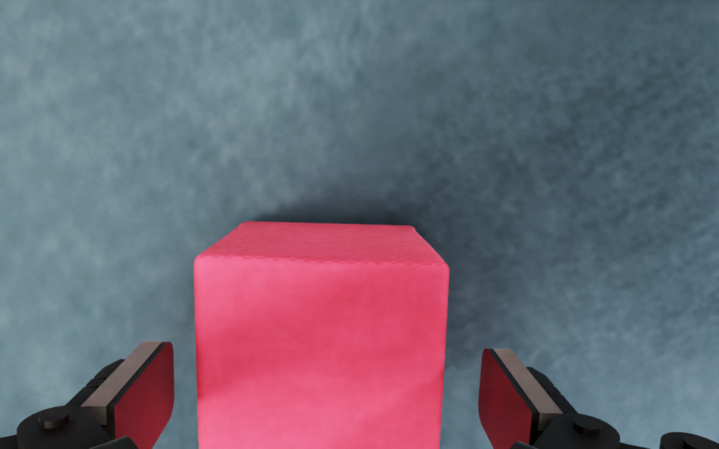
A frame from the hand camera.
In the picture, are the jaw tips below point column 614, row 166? Yes.
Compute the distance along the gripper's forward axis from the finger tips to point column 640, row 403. 7 cm.
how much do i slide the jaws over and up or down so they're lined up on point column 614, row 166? Right by 12 cm, up by 5 cm.
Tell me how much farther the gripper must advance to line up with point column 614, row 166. 7 cm.
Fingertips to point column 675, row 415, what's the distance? 17 cm.
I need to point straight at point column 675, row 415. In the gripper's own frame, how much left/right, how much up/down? Right by 15 cm, down by 6 cm.
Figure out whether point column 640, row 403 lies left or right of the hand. Right.
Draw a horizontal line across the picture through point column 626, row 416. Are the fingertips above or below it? Above.
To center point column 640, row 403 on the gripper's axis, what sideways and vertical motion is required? Right by 14 cm, down by 5 cm.
